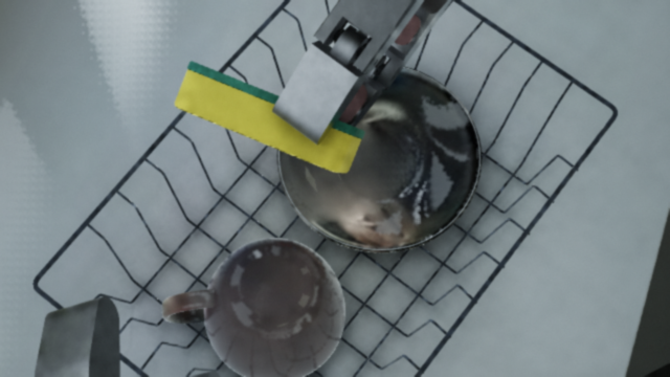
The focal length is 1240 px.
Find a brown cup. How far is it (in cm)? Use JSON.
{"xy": [281, 284], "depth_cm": 86.0}
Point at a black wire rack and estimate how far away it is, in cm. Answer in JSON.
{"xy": [447, 337], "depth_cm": 84.6}
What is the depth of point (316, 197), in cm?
95.0
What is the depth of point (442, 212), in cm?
94.1
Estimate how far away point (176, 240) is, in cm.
95.6
